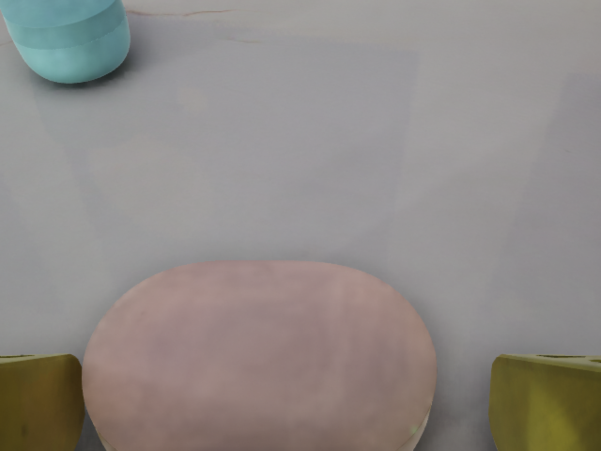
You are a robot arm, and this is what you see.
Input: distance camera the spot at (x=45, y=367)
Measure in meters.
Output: 0.085 meters.
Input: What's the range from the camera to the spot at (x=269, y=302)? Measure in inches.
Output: 3.8 inches.
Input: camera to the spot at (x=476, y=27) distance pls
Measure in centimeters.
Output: 24.0 centimeters.
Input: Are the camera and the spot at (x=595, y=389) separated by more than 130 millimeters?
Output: No.
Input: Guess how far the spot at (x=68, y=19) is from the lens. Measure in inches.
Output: 7.2 inches.
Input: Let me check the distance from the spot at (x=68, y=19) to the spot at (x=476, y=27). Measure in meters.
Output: 0.163 meters.
